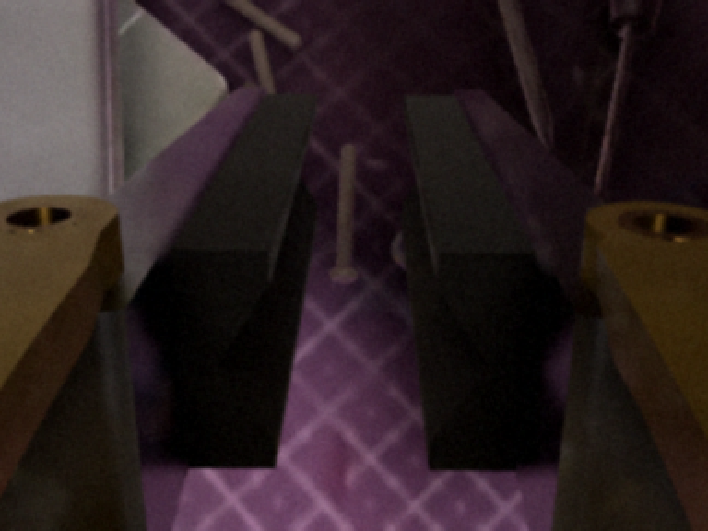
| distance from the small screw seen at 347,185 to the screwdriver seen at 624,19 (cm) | 6 |
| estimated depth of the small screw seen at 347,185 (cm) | 14 |
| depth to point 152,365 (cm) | 6 |
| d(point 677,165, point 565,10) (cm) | 3 |
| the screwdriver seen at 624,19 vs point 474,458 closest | point 474,458 |
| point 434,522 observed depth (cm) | 13 |
